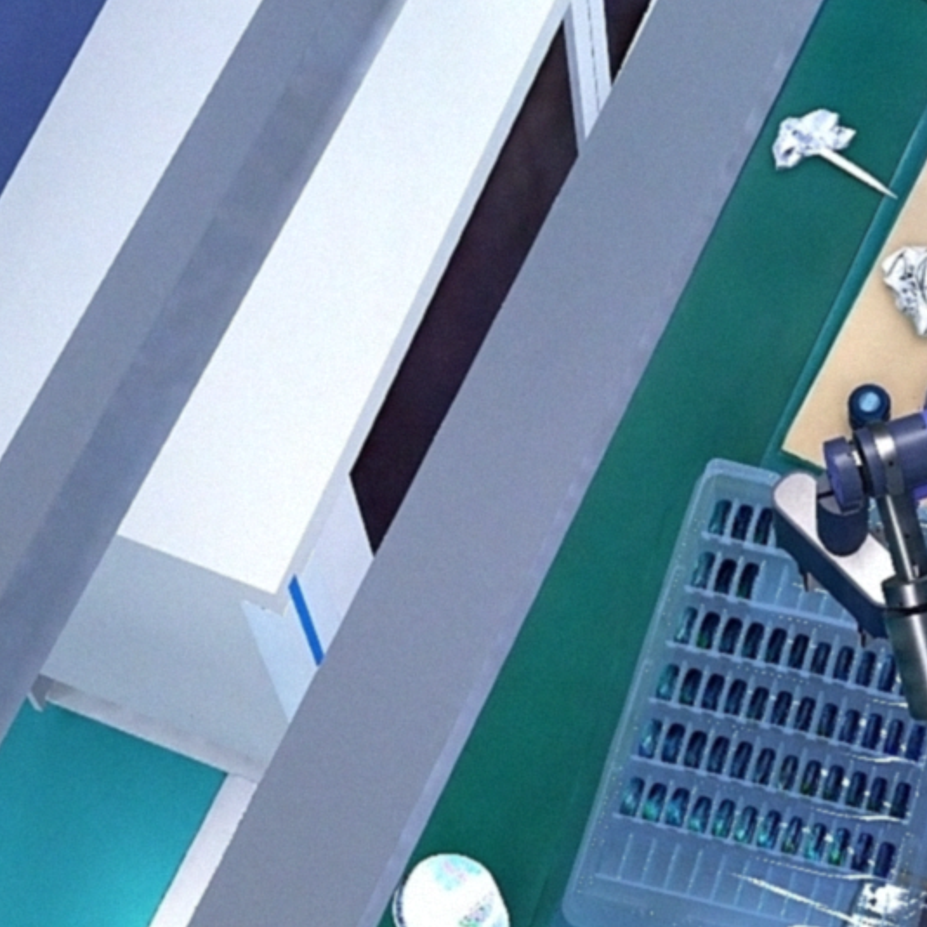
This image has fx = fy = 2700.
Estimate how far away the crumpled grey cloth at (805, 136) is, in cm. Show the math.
Actual size ~ 7.7 cm
Opposite edges: (772, 149), (838, 124)
Apparent size = sqrt((838 - 772)**2 + (149 - 124)**2) = 71 px
Depth = focal length * actual size / apparent size = 2700 * 7.7 / 71 = 292.8 cm
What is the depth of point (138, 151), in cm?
225.3
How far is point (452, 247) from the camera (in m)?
2.259
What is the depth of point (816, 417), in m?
2.789
